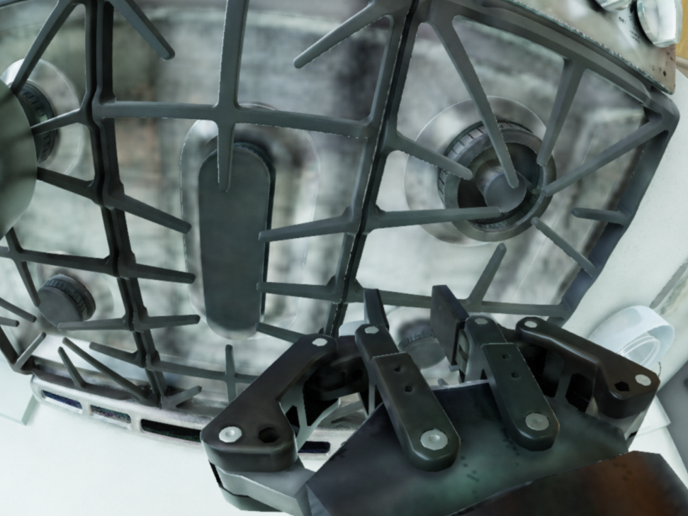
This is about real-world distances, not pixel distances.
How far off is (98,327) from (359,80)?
1.207 ft

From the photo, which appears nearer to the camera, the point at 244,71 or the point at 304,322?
the point at 244,71

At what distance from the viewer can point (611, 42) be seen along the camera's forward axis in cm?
20.1

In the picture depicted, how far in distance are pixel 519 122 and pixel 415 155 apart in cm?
13.7

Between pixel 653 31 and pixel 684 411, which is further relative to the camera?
pixel 684 411

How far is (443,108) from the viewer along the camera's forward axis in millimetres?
302

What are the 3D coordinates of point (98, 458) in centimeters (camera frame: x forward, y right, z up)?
(41.6, -38.1, -31.2)

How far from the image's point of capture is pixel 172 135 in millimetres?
299

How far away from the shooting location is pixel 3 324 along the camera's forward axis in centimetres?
33.0

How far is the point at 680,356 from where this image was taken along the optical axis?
23.28 inches

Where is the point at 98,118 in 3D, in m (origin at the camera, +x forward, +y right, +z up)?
(0.209, -0.178, 0.102)

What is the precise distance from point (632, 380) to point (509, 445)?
50 mm

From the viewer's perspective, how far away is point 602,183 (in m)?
0.316

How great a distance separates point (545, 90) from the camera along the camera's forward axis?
0.943ft

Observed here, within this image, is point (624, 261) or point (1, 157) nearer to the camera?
point (1, 157)

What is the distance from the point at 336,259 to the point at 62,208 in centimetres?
32.6

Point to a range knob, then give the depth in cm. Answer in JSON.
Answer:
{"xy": [667, 27], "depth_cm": 17.5}

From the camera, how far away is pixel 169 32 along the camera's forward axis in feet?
0.794
